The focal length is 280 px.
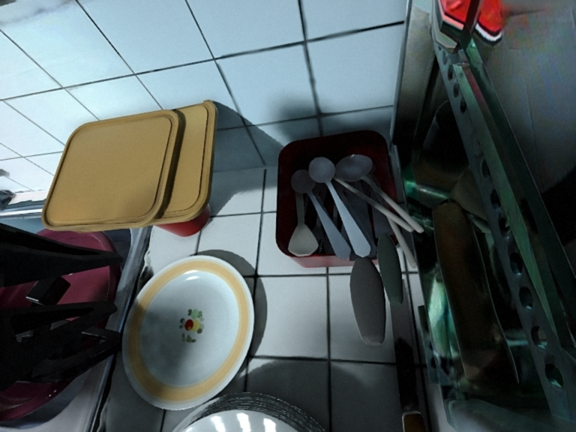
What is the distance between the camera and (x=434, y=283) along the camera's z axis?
0.316 meters

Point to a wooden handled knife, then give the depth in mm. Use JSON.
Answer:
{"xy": [406, 352], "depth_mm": 326}

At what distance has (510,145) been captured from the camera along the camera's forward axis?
153 mm

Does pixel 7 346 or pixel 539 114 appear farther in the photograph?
pixel 7 346

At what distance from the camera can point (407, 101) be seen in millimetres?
333

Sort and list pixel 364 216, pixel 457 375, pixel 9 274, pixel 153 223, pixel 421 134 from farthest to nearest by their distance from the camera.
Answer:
pixel 421 134 > pixel 364 216 > pixel 153 223 > pixel 457 375 > pixel 9 274

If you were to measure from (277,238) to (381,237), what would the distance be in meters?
0.129

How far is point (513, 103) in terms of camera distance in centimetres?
13.8

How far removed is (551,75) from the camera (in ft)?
0.368

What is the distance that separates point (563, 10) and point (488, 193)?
0.089 m

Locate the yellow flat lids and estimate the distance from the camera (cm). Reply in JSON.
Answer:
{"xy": [97, 187], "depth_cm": 37.3}

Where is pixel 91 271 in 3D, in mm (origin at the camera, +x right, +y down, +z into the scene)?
(-436, 124, 616)

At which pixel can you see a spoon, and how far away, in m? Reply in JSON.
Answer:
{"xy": [339, 245], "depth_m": 0.329}

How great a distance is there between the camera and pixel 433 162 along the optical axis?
13.73 inches

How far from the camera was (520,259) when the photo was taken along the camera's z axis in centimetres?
26.2

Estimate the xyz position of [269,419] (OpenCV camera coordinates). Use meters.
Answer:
(-0.019, 0.206, 0.281)

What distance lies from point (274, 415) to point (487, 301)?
24.1 cm

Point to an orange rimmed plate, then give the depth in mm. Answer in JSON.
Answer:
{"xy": [188, 323], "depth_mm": 410}

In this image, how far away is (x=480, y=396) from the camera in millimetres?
265

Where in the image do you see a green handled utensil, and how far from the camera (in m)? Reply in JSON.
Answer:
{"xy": [389, 259], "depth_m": 0.292}

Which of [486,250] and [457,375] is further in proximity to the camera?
[486,250]

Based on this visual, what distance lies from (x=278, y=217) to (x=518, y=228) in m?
0.279

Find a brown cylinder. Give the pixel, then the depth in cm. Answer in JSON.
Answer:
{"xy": [466, 253], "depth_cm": 28.9}
